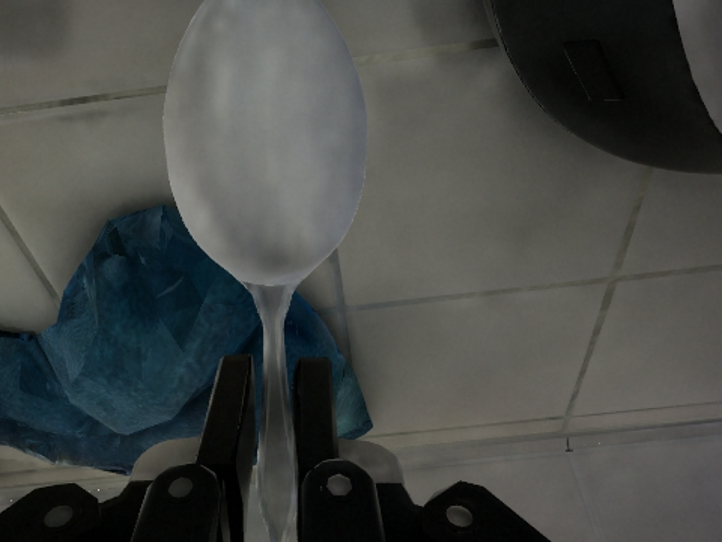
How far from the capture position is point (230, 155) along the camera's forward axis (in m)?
0.095

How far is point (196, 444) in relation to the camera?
4.68 inches

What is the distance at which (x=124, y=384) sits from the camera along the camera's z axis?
0.218 meters

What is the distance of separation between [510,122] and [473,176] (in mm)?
23

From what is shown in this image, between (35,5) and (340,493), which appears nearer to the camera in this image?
(340,493)

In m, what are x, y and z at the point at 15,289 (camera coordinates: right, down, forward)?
(-0.135, 0.007, 0.241)

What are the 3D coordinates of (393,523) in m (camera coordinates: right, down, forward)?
(0.005, 0.041, 0.104)

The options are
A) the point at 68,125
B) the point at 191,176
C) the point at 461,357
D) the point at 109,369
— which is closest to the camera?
the point at 191,176

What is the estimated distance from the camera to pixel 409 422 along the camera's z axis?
342mm

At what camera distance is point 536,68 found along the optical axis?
6.75 inches

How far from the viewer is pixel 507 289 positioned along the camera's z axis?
0.269 metres

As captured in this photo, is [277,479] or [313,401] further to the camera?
[277,479]

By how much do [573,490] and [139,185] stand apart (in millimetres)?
278

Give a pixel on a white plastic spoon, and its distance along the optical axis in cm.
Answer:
(248,151), 9.4 cm

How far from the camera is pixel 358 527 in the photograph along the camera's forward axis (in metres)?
0.096

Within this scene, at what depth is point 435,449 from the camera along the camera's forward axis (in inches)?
14.46

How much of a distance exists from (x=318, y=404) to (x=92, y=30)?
12.1 cm

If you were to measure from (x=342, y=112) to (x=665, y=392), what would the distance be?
30.3 centimetres
